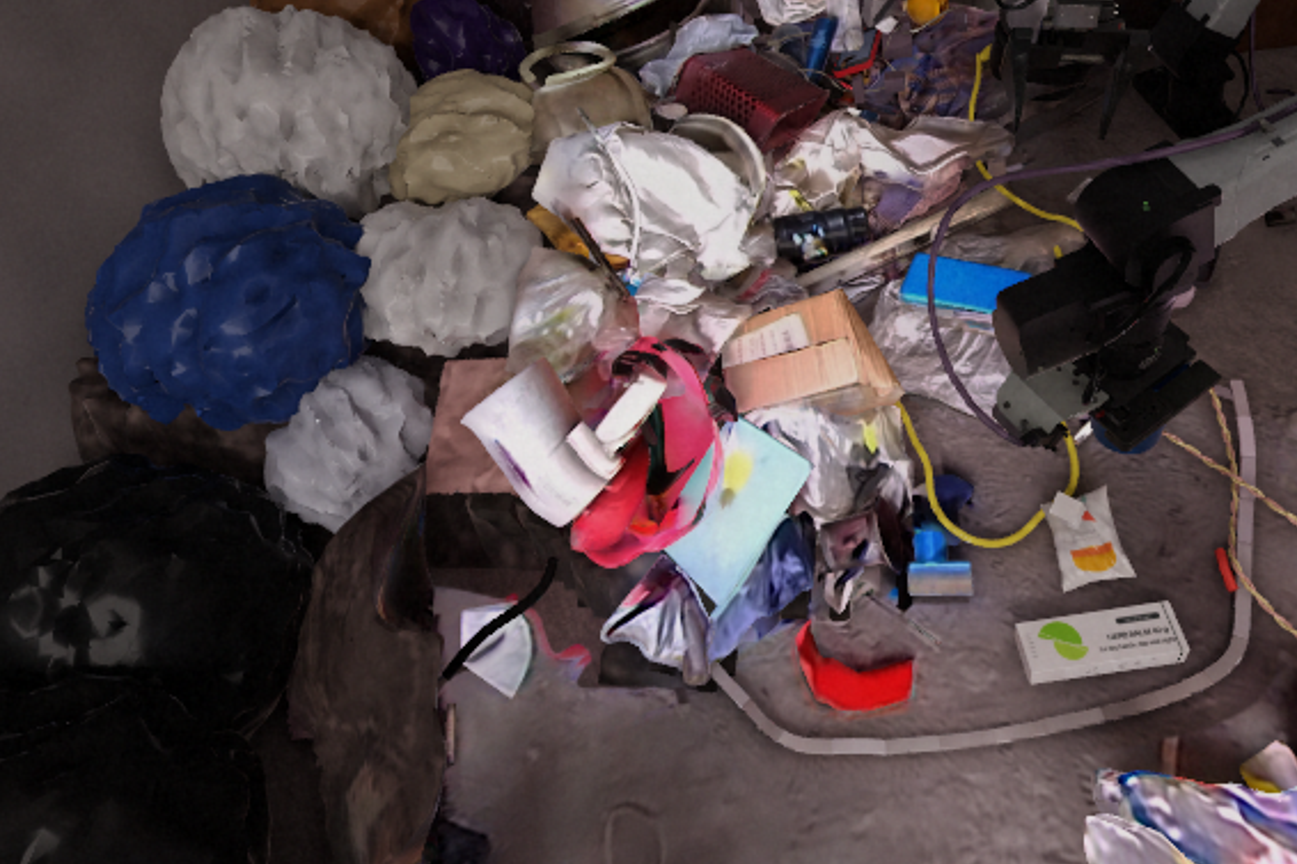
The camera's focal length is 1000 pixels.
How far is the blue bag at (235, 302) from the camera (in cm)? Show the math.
True span ≈ 29.9 cm
Edge pixels: (85, 325), (363, 283)
Span in the image = sqrt((363 - 85)^2 + (325 - 283)^2) = 281 px
Distance from the camera = focal length * true span / span in the image = 1000 * 29.9 / 281 = 106.4 cm
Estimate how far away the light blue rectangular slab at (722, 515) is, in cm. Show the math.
True span ≈ 16.1 cm
Edge pixels: (685, 572), (774, 437)
Span in the image = sqrt((774 - 685)^2 + (572 - 437)^2) = 162 px
Distance from the camera = focal length * true span / span in the image = 1000 * 16.1 / 162 = 99.4 cm
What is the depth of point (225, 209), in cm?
109.0
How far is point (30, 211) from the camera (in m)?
1.179
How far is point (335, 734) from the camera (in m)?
0.922
